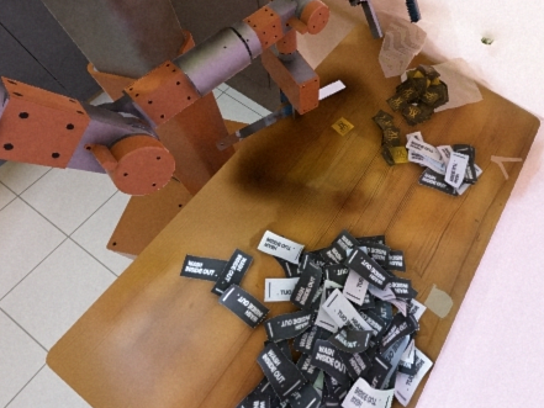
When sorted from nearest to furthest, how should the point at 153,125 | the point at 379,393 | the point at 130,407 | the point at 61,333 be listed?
the point at 153,125, the point at 379,393, the point at 130,407, the point at 61,333

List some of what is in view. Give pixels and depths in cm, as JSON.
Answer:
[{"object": "black tag", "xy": [236, 297], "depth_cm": 63.9}, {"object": "steel ruler", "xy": [274, 118], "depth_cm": 76.4}, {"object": "empty translucent bag", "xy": [401, 52], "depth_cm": 76.7}]

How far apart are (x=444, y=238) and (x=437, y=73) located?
0.42 metres

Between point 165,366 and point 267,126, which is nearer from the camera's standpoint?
point 165,366

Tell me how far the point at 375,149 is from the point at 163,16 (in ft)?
1.56

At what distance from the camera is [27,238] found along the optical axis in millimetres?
1551

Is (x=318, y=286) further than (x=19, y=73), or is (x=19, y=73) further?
(x=19, y=73)

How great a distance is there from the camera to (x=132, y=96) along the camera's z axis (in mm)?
435

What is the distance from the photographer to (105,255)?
1491 mm

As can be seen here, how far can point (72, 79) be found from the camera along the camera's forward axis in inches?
64.00

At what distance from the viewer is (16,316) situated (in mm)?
1450

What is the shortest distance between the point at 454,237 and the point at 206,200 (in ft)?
1.67

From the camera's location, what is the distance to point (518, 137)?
68.7 centimetres

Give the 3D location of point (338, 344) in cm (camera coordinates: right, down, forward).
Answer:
(11.9, 22.6, 56.0)

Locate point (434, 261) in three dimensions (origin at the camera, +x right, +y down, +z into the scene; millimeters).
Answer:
(326, 112, 619)

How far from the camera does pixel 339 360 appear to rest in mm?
563

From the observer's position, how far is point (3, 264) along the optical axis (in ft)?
5.00

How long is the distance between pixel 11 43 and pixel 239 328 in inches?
55.10
